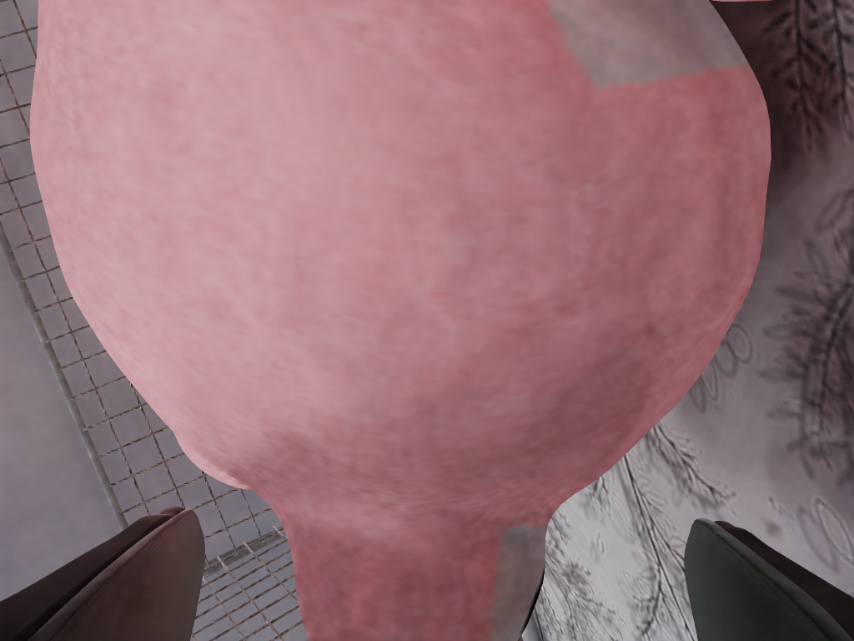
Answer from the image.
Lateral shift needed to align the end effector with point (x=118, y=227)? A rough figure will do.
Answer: Left 4 centimeters
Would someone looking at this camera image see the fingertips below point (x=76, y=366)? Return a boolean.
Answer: True
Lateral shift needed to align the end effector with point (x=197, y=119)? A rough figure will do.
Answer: Left 3 centimeters
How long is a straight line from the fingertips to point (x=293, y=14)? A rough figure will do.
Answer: 7 centimeters
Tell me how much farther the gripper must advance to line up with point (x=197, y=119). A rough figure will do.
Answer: 1 centimeter
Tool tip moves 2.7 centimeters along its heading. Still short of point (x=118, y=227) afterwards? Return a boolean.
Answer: False
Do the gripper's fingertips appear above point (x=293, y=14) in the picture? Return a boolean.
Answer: False
